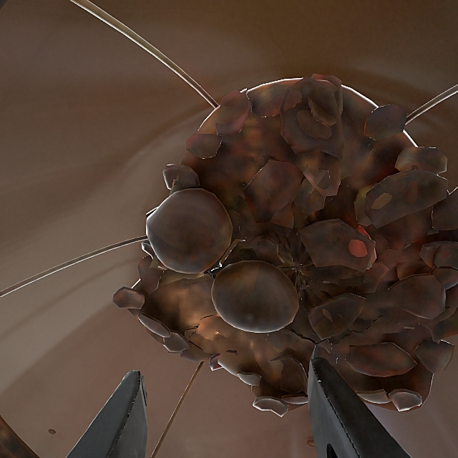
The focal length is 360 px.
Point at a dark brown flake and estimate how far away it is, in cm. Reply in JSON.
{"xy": [316, 240], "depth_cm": 11.6}
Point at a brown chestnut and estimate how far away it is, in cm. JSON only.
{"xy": [250, 304], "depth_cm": 11.2}
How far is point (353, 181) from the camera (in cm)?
10.7
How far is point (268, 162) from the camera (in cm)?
10.8
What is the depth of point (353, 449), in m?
0.066
